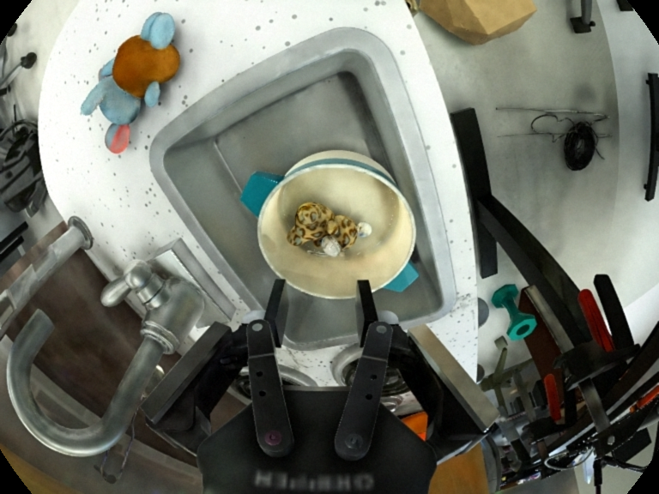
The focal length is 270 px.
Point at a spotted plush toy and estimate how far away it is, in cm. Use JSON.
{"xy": [319, 225], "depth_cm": 22.7}
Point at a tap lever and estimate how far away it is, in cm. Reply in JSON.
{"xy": [136, 270], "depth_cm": 16.8}
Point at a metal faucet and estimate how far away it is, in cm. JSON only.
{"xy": [40, 332], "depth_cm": 9.2}
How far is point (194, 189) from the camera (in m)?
0.193
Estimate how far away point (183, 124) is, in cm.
14.8
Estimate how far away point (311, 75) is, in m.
0.156
